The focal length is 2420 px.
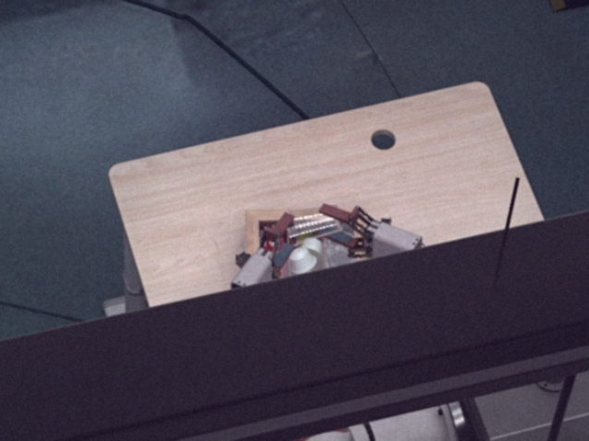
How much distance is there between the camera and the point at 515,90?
573.2 centimetres

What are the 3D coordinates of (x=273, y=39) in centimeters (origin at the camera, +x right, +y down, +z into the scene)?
(-4.9, -43.4, 578.3)

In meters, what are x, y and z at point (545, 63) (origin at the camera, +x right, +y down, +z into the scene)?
(0.599, -0.375, 5.776)

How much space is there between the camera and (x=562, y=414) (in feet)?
10.37

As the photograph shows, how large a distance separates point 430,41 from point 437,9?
0.323ft

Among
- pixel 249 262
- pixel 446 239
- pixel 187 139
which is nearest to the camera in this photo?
pixel 249 262

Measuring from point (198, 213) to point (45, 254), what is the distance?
806 mm

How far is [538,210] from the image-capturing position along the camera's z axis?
477.1cm

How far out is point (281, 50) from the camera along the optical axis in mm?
5766

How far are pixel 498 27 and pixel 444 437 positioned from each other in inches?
85.74

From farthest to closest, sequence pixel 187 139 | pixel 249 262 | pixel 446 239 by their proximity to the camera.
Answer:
pixel 187 139 > pixel 446 239 > pixel 249 262

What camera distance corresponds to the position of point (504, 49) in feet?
19.01

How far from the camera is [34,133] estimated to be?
221.13 inches

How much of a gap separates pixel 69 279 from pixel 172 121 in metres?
0.48

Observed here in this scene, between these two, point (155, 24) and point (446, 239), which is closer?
point (446, 239)

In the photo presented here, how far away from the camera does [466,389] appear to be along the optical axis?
291.9cm

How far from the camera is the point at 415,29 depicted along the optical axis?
581.4 cm

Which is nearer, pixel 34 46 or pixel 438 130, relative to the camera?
pixel 438 130

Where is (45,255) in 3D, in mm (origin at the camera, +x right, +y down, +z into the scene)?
(-560, 80, 5447)

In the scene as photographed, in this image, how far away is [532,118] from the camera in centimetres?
569.3

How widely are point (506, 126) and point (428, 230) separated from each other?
1.00m

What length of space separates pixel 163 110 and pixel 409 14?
0.66m

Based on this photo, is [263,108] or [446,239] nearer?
[446,239]
